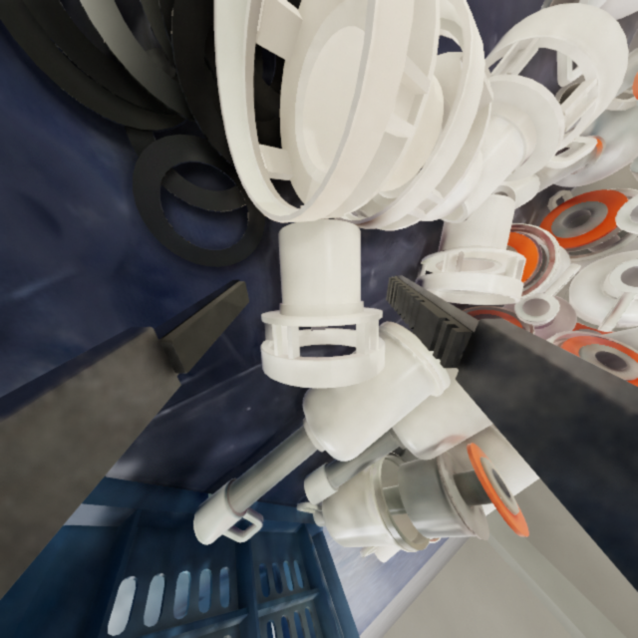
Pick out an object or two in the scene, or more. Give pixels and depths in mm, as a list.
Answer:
- white plastic fitting [322, 243]: 98 mm
- black ring [198, 148]: 98 mm

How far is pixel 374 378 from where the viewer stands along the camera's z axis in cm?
15.6

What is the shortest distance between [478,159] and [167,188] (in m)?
0.18

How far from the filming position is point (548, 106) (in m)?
0.11

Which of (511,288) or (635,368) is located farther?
(635,368)

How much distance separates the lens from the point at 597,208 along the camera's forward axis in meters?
0.21

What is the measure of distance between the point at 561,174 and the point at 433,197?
9.17 inches

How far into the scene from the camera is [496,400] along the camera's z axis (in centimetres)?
4.1

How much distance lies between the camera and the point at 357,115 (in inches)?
1.84

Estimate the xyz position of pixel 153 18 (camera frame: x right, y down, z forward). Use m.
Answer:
(-0.065, -0.117, 0.074)

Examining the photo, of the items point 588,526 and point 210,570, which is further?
point 210,570

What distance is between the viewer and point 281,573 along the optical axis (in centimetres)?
21.2

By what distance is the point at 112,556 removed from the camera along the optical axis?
0.418ft

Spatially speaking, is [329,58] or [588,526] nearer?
[588,526]

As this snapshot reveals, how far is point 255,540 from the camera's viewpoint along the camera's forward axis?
0.22 meters

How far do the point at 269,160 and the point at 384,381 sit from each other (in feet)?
0.54

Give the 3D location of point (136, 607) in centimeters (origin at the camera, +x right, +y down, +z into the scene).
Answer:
(-11.9, 18.8, 12.3)

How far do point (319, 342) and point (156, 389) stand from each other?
0.13m
